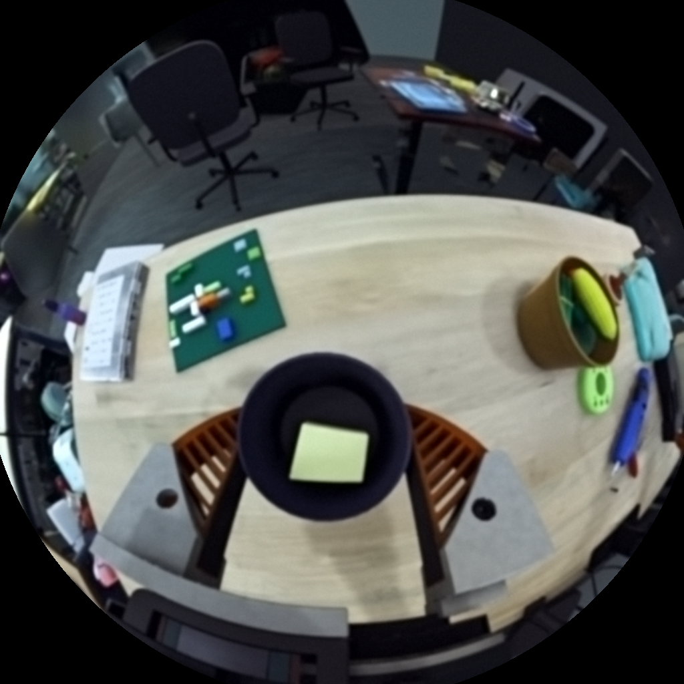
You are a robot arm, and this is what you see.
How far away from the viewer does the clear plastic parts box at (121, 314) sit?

26.0 centimeters

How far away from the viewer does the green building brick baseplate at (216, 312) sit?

28.3 centimeters

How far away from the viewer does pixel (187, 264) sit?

29.2 centimeters

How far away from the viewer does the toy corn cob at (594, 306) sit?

16.1 centimeters

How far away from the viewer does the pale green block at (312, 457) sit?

9.8 centimeters

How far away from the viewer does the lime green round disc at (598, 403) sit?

21.8 centimeters

